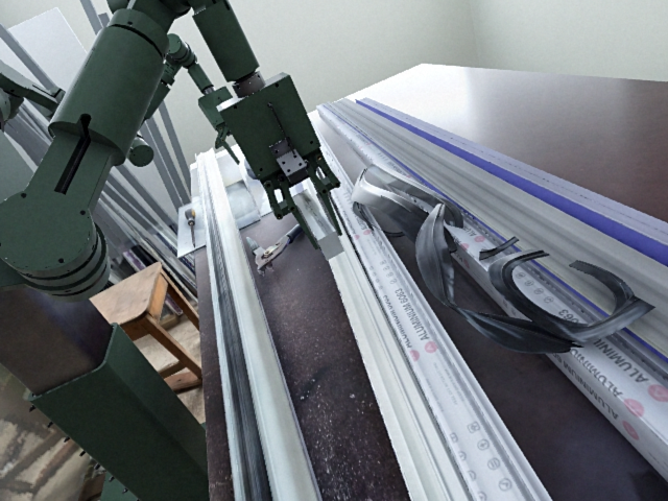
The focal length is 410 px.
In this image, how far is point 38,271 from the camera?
31.7 cm

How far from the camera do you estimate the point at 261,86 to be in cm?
47.7

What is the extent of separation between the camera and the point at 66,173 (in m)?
0.348

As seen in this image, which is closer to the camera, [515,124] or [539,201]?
[539,201]

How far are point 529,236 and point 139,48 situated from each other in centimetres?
54.6

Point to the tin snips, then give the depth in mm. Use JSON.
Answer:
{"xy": [267, 265], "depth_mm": 854}

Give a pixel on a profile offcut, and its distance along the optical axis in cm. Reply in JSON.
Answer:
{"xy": [328, 243], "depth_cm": 60.3}

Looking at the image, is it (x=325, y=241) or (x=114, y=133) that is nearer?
(x=114, y=133)

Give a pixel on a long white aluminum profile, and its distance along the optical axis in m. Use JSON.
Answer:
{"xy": [290, 454], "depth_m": 0.480}

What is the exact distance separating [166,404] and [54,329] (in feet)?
0.999

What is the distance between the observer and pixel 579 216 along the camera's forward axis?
2.051 feet

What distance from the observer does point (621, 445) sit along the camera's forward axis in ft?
1.281

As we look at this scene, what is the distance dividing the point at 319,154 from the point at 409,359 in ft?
0.913

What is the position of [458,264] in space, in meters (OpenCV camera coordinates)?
(0.208, 0.023, 0.690)

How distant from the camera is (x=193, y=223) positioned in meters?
1.245

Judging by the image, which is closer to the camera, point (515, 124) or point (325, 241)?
point (325, 241)

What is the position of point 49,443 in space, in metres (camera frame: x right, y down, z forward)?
(-1.099, 0.744, 1.603)

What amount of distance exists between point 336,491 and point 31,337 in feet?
1.846

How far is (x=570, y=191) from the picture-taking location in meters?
0.671

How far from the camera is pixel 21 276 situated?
35.5cm
